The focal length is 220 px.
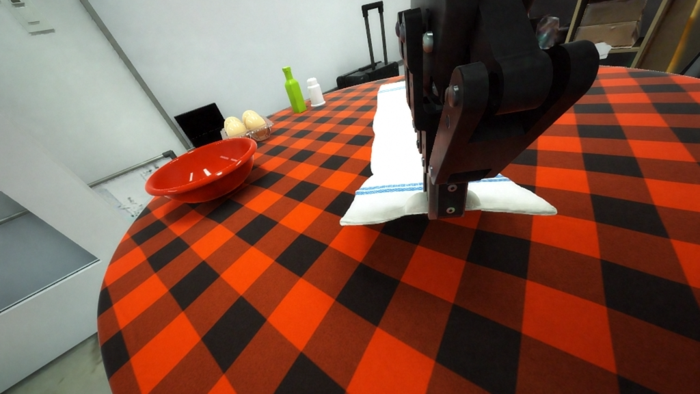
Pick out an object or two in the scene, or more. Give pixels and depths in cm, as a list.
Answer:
- red bowl (223, 162): 41.2 cm
- white container (318, 101): 66.7 cm

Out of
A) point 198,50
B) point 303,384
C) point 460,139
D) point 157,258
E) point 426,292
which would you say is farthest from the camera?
point 198,50

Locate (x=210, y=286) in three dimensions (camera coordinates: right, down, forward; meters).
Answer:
(-0.135, 0.087, 0.218)

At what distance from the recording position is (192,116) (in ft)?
3.79

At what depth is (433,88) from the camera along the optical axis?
3.50 inches

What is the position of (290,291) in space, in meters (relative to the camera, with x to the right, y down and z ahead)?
(-0.051, 0.082, 0.195)

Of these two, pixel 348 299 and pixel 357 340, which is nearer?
pixel 357 340

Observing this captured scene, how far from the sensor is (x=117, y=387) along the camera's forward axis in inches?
6.39

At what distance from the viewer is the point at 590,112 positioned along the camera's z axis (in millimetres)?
326

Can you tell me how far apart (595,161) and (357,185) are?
26.5cm

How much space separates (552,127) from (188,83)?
143.7cm

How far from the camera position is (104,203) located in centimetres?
95.2

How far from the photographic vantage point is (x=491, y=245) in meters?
0.19

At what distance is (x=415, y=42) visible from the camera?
0.08 metres

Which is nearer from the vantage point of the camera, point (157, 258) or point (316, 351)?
point (316, 351)

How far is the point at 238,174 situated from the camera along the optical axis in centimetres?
32.4

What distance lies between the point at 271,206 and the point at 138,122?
4.025 ft

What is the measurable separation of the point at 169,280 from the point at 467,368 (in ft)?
0.92
